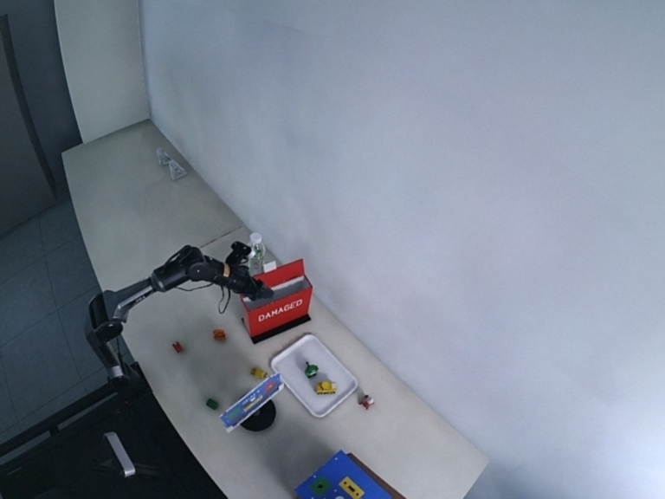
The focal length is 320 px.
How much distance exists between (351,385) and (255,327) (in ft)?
1.242

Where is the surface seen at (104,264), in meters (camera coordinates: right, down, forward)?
(-0.978, 0.065, 1.148)

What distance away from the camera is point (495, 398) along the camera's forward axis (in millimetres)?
751

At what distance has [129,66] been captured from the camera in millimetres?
1583

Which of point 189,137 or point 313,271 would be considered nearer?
point 313,271

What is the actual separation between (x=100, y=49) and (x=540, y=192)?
228.8cm

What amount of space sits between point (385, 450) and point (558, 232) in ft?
2.727

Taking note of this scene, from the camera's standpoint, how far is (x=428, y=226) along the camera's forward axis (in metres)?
0.686

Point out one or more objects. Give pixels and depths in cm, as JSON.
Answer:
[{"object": "white tray", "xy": [294, 373], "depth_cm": 102.7}, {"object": "stand", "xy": [261, 421], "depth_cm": 88.7}, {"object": "box", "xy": [390, 489], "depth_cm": 69.2}, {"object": "upright panel", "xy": [234, 417], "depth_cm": 75.9}]

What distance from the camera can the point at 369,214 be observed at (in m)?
0.808

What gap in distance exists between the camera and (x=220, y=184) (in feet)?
4.743

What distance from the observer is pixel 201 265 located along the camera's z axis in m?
0.667

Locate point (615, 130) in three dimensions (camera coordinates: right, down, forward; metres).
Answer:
(0.411, -0.173, 0.320)

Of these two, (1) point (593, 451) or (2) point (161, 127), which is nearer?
(1) point (593, 451)

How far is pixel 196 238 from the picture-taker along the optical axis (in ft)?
4.353

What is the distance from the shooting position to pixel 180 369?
96.0 centimetres

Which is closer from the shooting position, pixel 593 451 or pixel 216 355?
pixel 593 451

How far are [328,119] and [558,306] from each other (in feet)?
2.178
